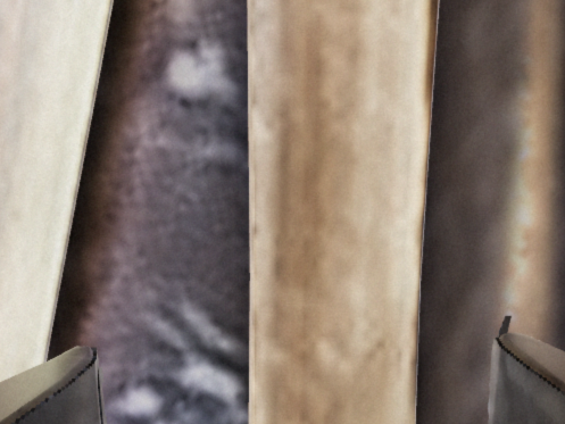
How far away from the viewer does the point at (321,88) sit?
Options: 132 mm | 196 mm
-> 132 mm
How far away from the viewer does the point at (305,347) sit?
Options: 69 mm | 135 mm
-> 135 mm
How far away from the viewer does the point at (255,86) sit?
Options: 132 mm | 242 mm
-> 132 mm
